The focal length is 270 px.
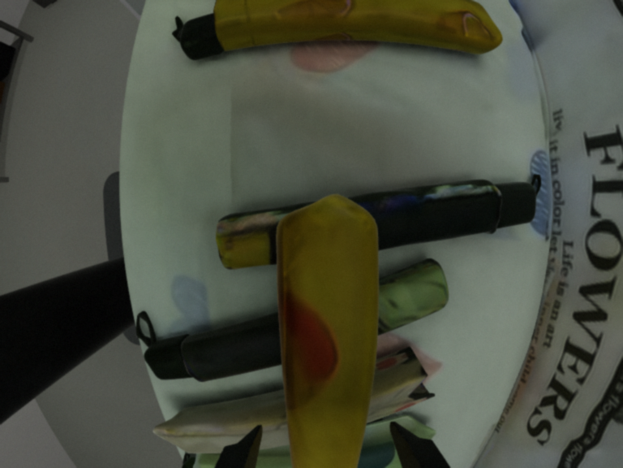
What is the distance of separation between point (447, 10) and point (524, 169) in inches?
6.23

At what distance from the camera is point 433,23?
0.490 feet

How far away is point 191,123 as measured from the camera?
19.8cm

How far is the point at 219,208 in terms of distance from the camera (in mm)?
206

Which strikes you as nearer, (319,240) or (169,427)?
(319,240)

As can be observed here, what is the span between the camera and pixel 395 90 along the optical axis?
0.195 meters

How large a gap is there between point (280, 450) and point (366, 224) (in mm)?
243

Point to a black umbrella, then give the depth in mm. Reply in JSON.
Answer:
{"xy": [251, 348], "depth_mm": 181}

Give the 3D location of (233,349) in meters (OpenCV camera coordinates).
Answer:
(-0.057, 0.084, 0.181)

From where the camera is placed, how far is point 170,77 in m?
0.193

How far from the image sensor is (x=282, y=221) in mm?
133

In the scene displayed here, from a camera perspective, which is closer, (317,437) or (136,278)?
(317,437)

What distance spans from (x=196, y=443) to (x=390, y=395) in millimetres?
172

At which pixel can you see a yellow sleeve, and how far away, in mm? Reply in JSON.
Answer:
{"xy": [320, 248], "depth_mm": 122}

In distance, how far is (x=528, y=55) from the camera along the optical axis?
186mm

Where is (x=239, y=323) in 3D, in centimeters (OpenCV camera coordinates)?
(-5.6, 7.0, 20.1)

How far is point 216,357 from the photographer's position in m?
0.183

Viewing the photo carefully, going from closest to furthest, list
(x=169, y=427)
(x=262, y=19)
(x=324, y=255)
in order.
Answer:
1. (x=324, y=255)
2. (x=262, y=19)
3. (x=169, y=427)

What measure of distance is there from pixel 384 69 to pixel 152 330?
1.003ft
